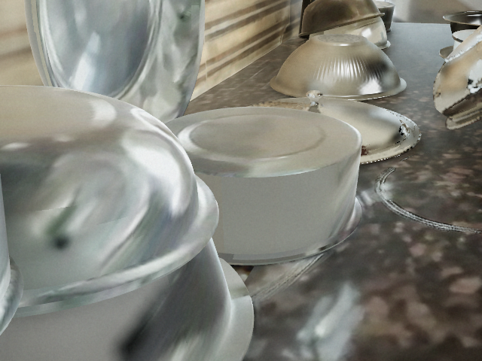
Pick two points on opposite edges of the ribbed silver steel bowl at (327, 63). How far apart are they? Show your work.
Actual size ≈ 14.9 cm
Opposite edges: (283, 63), (396, 70)
Size in the image = √((396 − 283)² + (70 − 63)²) = 113 px
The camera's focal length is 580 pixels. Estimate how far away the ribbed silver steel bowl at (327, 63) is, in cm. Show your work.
Depth = focal length × actual size ÷ size in the image = 580 × 14.9 ÷ 113 = 76.5 cm
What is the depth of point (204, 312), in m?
0.280
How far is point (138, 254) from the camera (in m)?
0.229
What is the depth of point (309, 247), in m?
0.383
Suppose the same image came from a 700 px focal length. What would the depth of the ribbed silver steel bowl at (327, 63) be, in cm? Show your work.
Depth = focal length × actual size ÷ size in the image = 700 × 14.9 ÷ 113 = 92.3 cm
